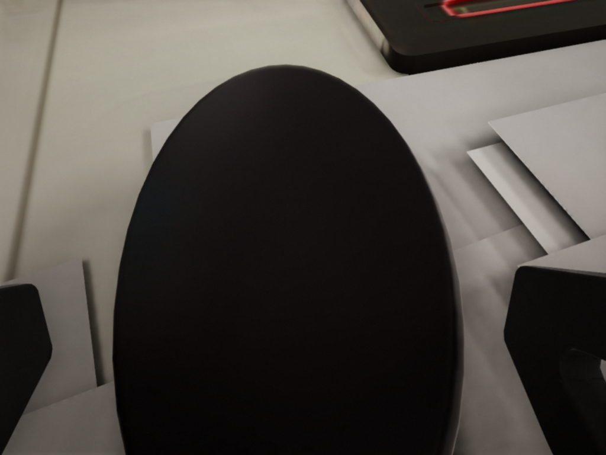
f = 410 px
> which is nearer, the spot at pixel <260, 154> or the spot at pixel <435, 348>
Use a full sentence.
In the depth comparison of the spot at pixel <260, 154> and the spot at pixel <435, 348>, the closer one is the spot at pixel <435, 348>.
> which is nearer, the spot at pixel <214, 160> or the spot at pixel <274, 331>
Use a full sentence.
In the depth comparison of the spot at pixel <214, 160> and the spot at pixel <274, 331>, the closer one is the spot at pixel <274, 331>.
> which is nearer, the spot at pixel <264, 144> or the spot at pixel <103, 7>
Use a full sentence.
In the depth comparison of the spot at pixel <264, 144> and the spot at pixel <103, 7>, the closer one is the spot at pixel <264, 144>.
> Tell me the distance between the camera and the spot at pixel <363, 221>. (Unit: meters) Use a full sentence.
The spot at pixel <363, 221> has a depth from the camera of 0.076 meters.
